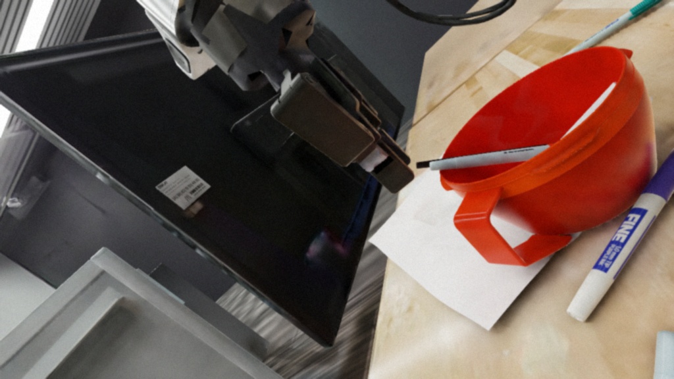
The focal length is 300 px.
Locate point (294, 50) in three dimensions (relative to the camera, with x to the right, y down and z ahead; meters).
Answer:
(-0.028, -0.090, 0.196)

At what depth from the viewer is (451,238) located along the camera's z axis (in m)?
0.324

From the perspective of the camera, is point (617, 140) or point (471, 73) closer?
point (617, 140)

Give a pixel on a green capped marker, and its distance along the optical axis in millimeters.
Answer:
(621, 22), 360 millimeters

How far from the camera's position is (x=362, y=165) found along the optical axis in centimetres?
20.2

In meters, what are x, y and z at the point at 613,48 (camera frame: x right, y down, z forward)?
(0.177, -0.091, 0.194)

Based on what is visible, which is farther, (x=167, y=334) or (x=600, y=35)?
(x=167, y=334)

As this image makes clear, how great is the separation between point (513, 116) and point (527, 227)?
0.119 m

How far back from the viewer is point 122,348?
840 millimetres

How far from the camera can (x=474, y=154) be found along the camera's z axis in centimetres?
25.5

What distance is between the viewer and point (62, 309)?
2.641 feet

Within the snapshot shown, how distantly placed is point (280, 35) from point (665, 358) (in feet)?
0.802

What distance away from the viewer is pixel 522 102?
280 mm

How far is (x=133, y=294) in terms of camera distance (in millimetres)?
873

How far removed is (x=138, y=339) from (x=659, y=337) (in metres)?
1.073

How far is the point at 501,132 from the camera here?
296 millimetres

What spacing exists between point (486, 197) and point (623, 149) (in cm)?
7.5
